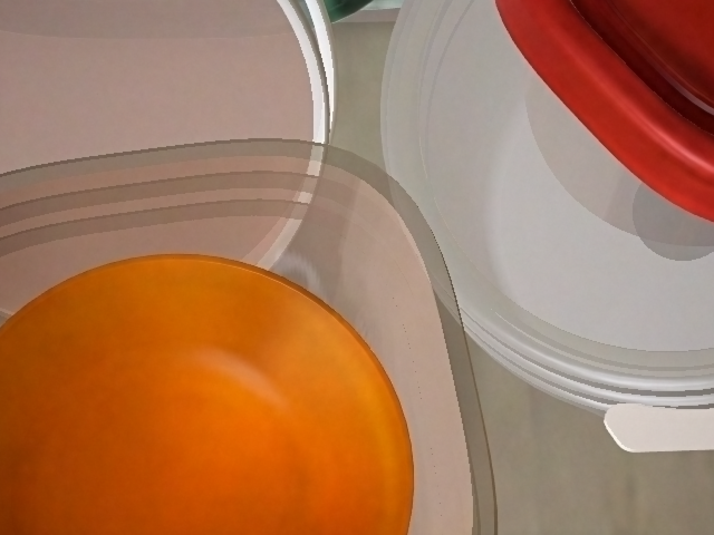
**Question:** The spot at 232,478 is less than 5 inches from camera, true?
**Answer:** No.

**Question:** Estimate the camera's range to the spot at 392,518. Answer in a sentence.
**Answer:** From where the picture was taken, the spot at 392,518 is about 11.3 inches away.

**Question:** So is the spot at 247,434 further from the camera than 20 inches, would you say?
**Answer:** No.

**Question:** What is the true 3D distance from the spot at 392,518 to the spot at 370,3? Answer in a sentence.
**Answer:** The estimated distance from the spot at 370,3 to the spot at 392,518 is 4.5 inches.

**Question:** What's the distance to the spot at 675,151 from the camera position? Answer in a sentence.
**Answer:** Measured from the camera, the spot at 675,151 is 9.6 inches away.

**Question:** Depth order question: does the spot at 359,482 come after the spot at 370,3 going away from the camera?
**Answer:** No.

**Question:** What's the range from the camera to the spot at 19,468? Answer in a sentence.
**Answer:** The spot at 19,468 appears at a camera distance of 11.6 inches.

